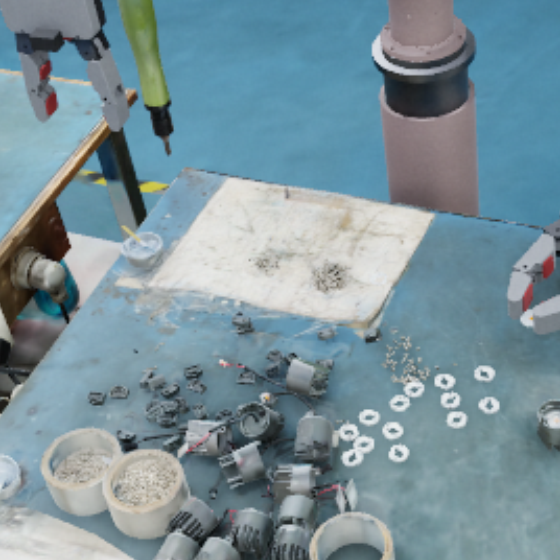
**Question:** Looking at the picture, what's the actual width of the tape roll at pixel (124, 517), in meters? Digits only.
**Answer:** 0.10

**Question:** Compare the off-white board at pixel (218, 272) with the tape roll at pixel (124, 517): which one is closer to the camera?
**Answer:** tape roll

